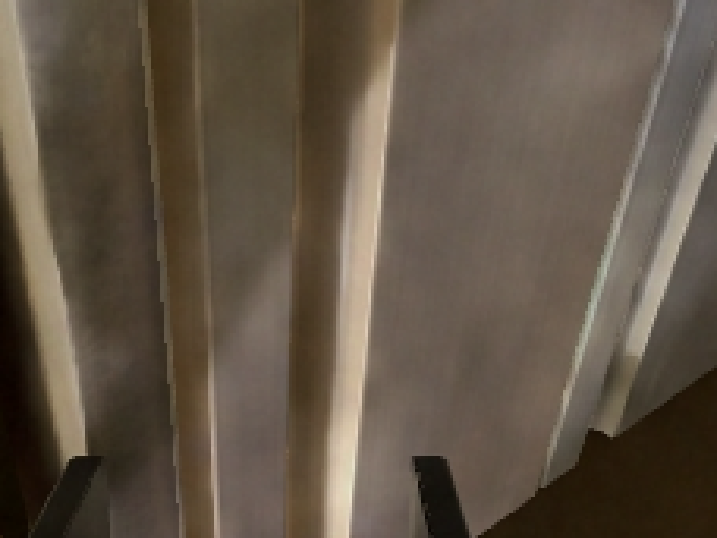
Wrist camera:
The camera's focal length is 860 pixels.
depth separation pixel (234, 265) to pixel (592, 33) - 0.038 metres
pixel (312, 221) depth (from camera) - 0.188 metres
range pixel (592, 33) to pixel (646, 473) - 0.310 metres
